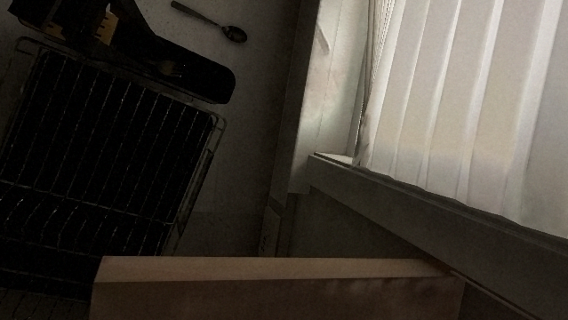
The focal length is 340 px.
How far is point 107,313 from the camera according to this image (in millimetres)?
223

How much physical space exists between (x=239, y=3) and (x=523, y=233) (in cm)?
66.3

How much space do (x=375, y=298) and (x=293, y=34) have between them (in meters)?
0.631

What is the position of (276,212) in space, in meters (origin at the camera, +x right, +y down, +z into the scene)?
(-0.018, 0.116, 0.775)

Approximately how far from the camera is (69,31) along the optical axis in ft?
1.156

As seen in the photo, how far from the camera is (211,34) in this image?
71.1 cm

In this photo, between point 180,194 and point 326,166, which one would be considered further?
point 180,194

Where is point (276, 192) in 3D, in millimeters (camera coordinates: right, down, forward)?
(-16, 72, 782)

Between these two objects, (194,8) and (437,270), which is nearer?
(437,270)

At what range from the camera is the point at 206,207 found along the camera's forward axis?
0.775 meters

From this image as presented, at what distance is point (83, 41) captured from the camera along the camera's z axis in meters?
0.396

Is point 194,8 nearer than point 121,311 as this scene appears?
No

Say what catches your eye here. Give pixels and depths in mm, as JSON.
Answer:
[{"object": "fork", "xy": [164, 66], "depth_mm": 537}, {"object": "black dish rack", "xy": [119, 164], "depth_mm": 650}, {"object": "spoon", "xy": [234, 32], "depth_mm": 723}]

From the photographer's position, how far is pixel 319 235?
0.621 m

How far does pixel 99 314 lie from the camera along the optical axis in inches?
8.72

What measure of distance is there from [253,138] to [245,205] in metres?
0.161

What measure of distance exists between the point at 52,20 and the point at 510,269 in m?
0.511

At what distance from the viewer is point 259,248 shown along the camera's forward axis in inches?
32.19
